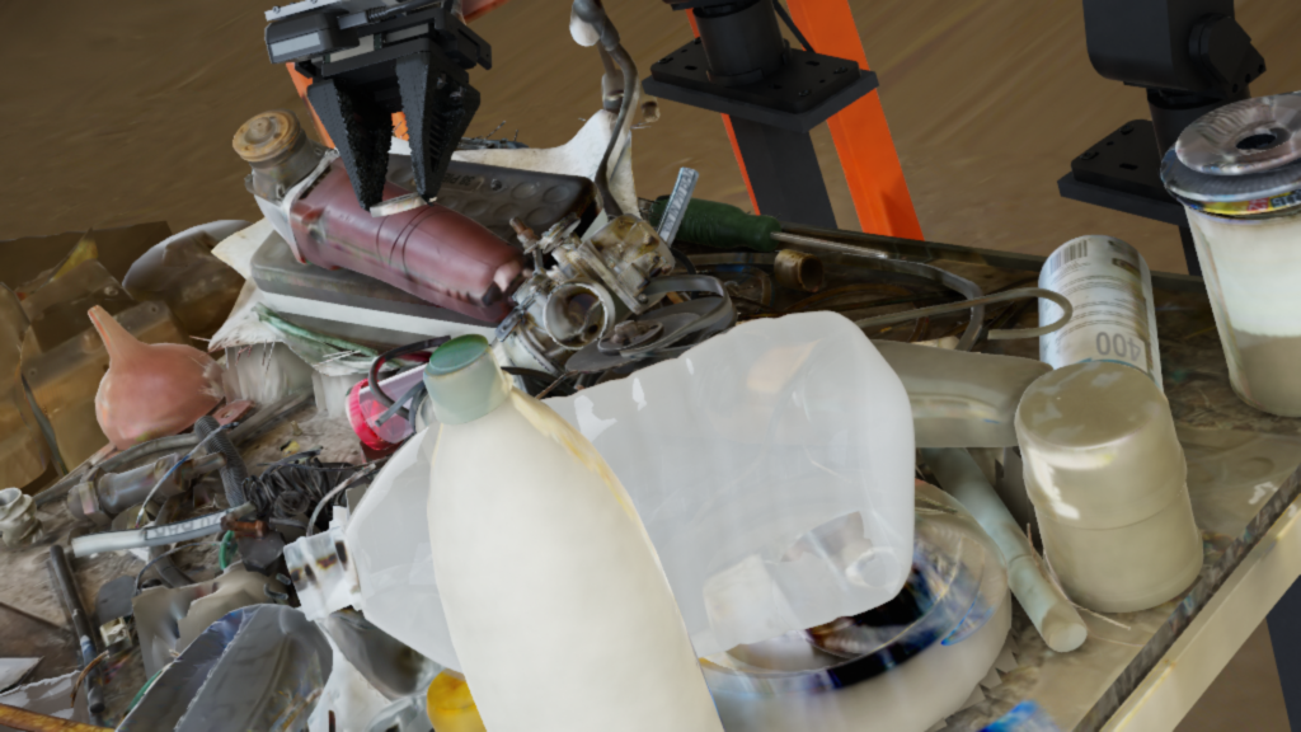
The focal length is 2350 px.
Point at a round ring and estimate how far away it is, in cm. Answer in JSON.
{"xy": [923, 581], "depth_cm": 118.3}
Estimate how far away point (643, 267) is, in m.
1.46
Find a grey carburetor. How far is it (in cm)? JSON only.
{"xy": [614, 254], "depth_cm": 145.8}
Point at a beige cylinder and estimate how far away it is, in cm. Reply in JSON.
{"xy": [1105, 510], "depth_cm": 116.2}
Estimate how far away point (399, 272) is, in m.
1.55
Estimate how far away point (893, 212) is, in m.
2.54
